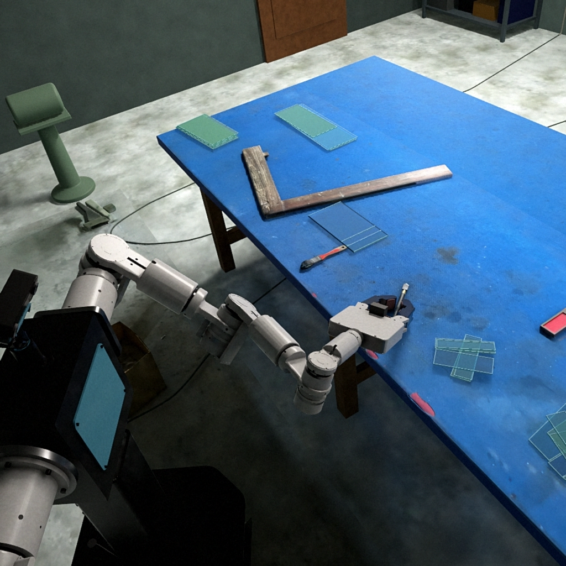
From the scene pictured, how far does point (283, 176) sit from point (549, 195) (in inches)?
37.27

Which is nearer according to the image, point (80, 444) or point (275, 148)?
point (80, 444)

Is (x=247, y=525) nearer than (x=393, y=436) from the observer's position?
Yes

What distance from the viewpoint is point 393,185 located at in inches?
78.01

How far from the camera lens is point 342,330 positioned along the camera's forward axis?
52.67 inches

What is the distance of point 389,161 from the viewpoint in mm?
2137

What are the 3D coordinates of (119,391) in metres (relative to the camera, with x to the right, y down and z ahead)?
(-0.374, 0.249, 1.269)

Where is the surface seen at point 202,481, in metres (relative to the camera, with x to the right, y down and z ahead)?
(-0.263, 0.644, 1.800)

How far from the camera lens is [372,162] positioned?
2144 millimetres

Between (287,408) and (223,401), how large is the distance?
0.920 feet

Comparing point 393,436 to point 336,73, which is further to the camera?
point 336,73

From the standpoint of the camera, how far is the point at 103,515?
1.359 metres

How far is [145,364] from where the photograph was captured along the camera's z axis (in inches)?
89.56

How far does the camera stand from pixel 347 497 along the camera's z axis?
77.54 inches

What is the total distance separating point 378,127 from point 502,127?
48.9 cm

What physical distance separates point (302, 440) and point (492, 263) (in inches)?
39.72

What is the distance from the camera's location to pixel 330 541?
6.117 feet

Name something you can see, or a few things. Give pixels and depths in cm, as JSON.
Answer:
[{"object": "clear glass pane", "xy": [345, 224], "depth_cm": 186.1}]
